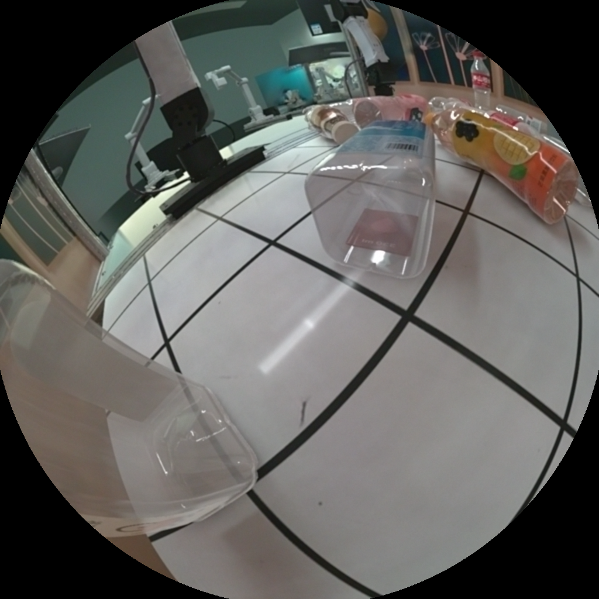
> what depth is the clear plastic bottle at 386,169 at
(in centimeters) A rough figure will do.
6 cm.
> I wonder if the brown plastic bottle at 329,116 is further away from the camera than the orange plastic bottle at 471,135.
Yes.
> At what distance from the camera does the point at 324,333 appear? (in centimeters) A rough figure will do.
9 cm.
